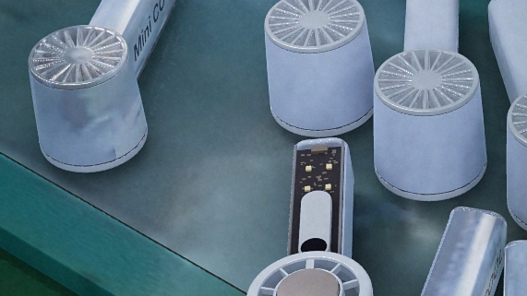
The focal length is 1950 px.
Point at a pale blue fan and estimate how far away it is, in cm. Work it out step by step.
Position in the image: (300, 88)
Edge pixels: (264, 28), (366, 19)
Span in the image = sqrt((366 - 264)^2 + (28 - 19)^2) = 102 px
True span: about 5.5 cm
Distance from the camera = focal length * true span / span in the image = 1950 * 5.5 / 102 = 105.1 cm
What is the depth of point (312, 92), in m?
1.036
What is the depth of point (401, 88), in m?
0.999
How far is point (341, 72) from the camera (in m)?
1.031
